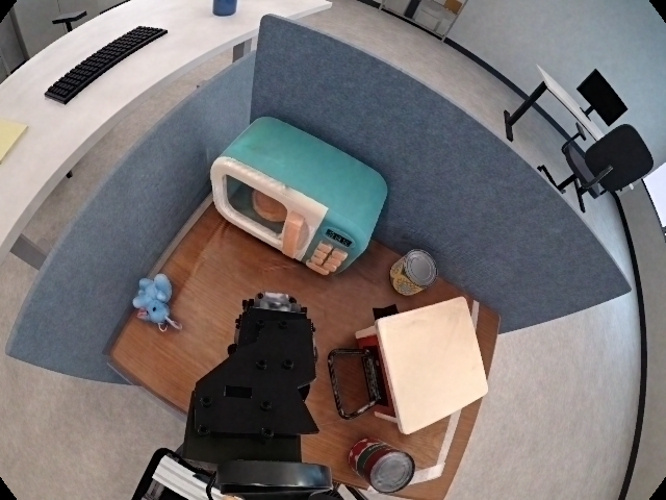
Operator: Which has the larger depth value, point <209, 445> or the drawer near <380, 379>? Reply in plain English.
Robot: Checking point <209, 445> against the drawer near <380, 379>, the farther from the camera turns out to be the drawer near <380, 379>.
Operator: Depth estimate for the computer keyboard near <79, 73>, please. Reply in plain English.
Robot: Relative to the camera, the computer keyboard near <79, 73> sits at a depth of 36.6 cm.
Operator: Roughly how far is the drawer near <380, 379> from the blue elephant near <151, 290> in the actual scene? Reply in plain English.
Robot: A straight line from the drawer near <380, 379> to the blue elephant near <151, 290> would be 32.8 cm long.
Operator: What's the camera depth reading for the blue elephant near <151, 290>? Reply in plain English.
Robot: Relative to the camera, the blue elephant near <151, 290> sits at a depth of 31.7 cm.
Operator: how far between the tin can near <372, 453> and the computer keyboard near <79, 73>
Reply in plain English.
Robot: Taking depth into account, the tin can near <372, 453> and the computer keyboard near <79, 73> are 95.2 cm apart.
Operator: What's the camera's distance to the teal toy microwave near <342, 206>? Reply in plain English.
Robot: Judging by eye, the teal toy microwave near <342, 206> is 30.8 cm from the camera.
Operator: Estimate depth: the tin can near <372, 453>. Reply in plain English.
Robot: Seen from the camera, the tin can near <372, 453> lies at a depth of 28.6 cm.
